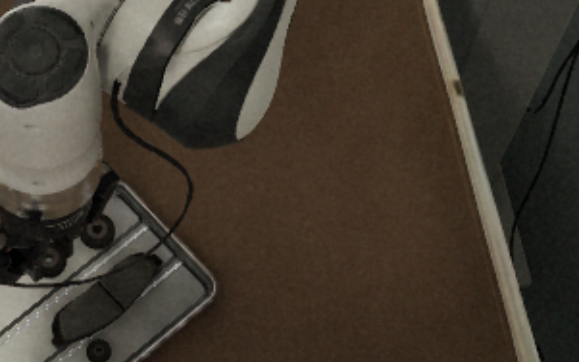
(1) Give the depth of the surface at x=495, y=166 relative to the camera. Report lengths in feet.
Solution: 7.6
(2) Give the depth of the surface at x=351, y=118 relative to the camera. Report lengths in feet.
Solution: 5.1
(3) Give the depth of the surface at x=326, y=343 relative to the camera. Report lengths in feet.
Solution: 4.8
